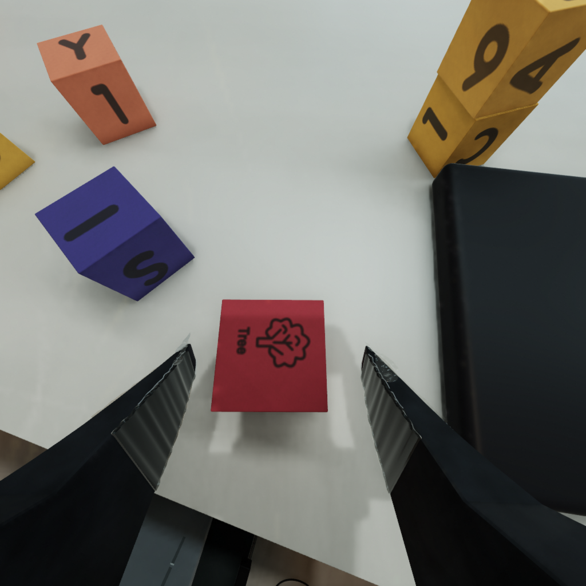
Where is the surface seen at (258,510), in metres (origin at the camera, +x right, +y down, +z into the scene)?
(-0.019, 0.117, 0.130)

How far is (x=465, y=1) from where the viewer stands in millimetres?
290

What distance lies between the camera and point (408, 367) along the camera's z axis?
15.4cm

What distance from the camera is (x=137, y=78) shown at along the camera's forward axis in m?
0.242

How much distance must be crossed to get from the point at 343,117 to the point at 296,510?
0.303 m

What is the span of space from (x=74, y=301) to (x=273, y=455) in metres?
0.168

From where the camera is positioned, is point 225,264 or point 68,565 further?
point 225,264

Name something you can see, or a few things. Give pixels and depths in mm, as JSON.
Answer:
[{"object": "orange letter block", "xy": [121, 103], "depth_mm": 194}, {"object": "red letter block", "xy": [264, 351], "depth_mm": 108}]

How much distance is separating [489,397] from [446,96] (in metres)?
0.200

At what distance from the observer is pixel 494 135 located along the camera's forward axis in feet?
0.580

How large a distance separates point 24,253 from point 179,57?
0.803 ft

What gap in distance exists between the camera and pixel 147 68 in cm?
24.7

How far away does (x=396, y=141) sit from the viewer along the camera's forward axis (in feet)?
0.710

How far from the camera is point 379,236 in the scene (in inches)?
7.27

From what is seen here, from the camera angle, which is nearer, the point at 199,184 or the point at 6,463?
the point at 199,184

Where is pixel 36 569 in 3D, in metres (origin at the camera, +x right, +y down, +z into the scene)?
(-0.050, 0.054, 0.047)

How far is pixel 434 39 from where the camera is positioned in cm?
26.6
